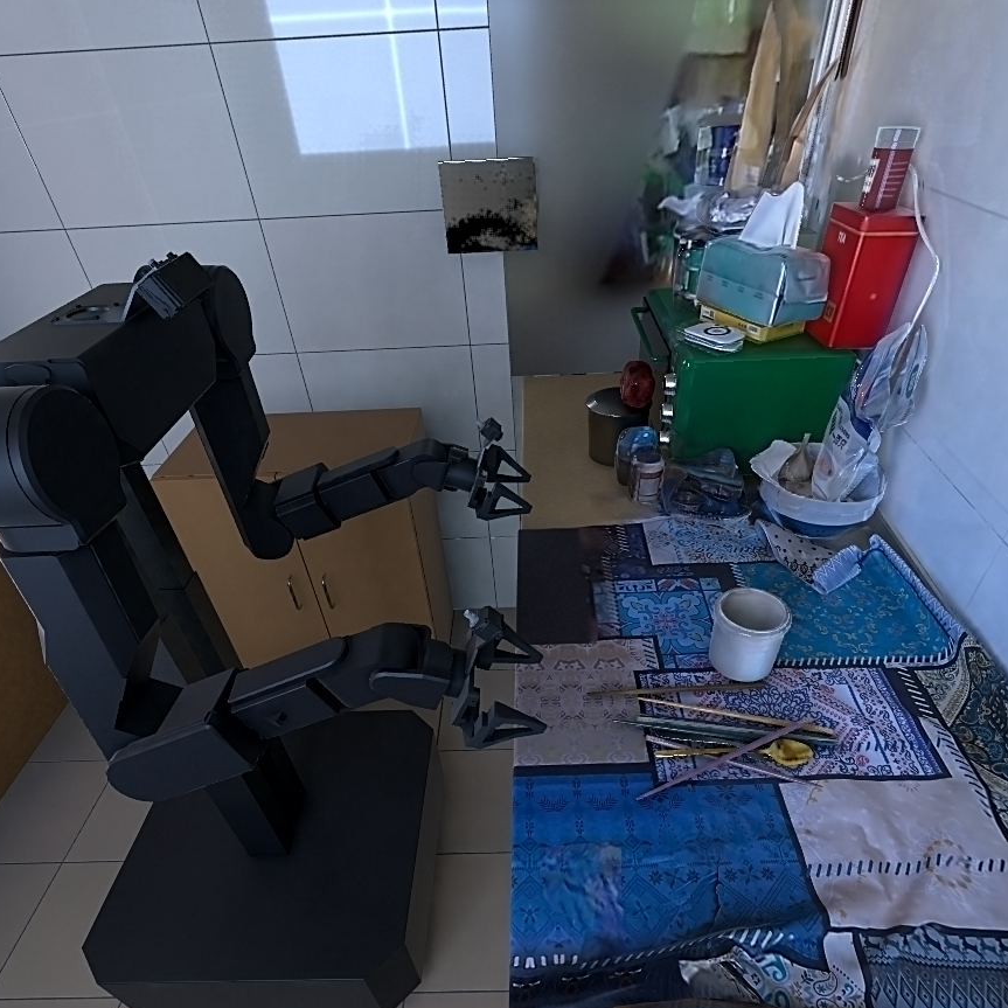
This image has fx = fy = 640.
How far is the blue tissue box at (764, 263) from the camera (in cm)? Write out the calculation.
Actual size ≈ 20.2 cm
Endpoints: (697, 285), (810, 249)
Size in the image = √((810 - 697)² + (285 - 249)²) = 119 px
Depth = focal length × actual size / size in the image = 640 × 20.2 / 119 = 108.6 cm
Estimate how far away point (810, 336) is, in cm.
113.2
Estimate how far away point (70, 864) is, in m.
1.57
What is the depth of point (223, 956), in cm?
116.3
